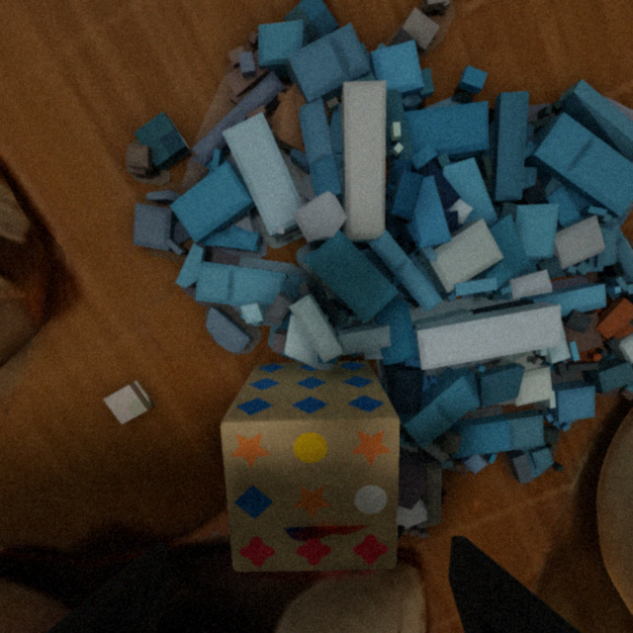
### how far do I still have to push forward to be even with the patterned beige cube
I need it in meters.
0.016 m

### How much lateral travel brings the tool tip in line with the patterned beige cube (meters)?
0.009 m right

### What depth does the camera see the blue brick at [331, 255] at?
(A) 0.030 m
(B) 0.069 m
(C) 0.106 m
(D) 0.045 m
C

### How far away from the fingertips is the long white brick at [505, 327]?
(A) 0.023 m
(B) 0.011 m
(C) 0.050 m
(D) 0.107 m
D

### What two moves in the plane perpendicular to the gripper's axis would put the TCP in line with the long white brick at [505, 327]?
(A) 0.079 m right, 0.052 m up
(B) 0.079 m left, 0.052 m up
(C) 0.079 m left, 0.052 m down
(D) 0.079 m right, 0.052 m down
A

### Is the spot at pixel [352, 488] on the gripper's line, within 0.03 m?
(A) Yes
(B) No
A

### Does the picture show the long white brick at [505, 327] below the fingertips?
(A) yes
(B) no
B

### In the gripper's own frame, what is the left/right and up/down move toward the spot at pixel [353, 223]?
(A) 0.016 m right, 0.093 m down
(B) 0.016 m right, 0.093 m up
B

